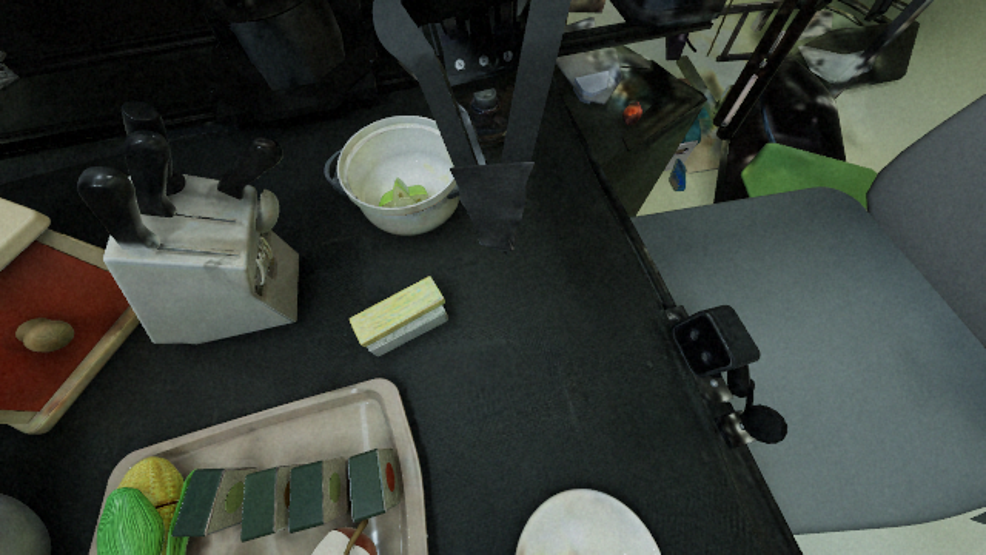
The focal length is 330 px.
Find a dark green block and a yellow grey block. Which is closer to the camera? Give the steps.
Dark green block: pixel (367, 475), depth ≈ 22.0 cm
Yellow grey block: pixel (405, 335), depth ≈ 28.4 cm
Compare the depths: 22.0 < 28.4
Closer to the camera: dark green block
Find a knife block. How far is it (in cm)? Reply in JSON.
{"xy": [181, 302], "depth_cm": 23.4}
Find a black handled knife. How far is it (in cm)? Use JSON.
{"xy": [105, 202], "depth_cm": 15.1}
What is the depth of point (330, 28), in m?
0.389
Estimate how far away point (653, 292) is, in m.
0.314
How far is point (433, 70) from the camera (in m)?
0.093
